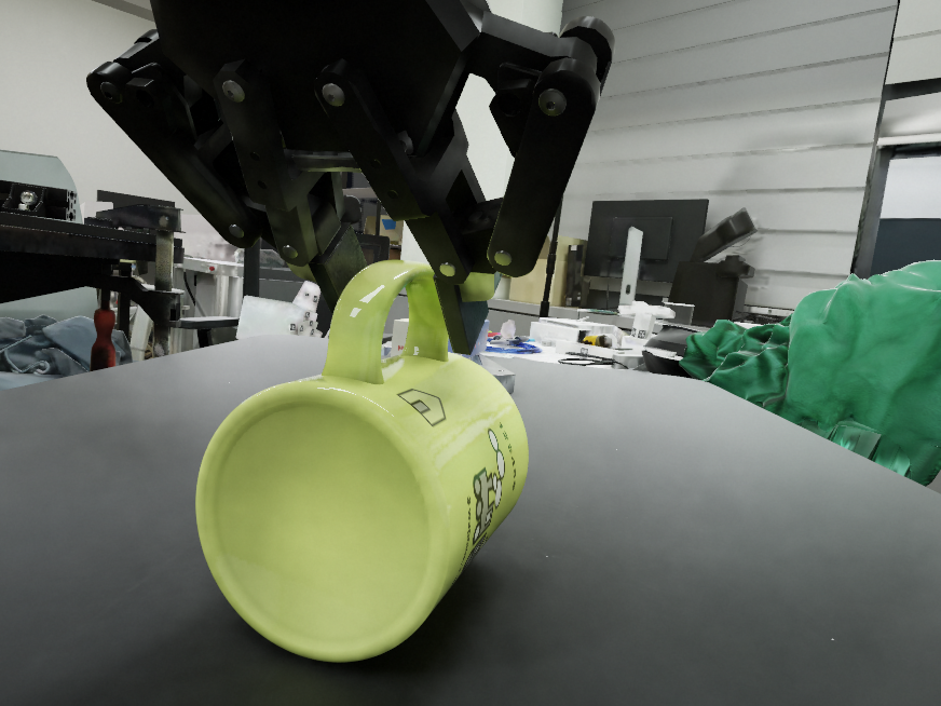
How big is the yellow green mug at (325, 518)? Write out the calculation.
True size ~ 11.7 cm
Edges: (239, 614), (469, 359)
Size in pixels = sqrt((469 - 239)**2 + (614 - 359)**2) = 343 px
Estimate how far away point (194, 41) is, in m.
0.149
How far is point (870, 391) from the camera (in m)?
0.817
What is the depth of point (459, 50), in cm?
13.1
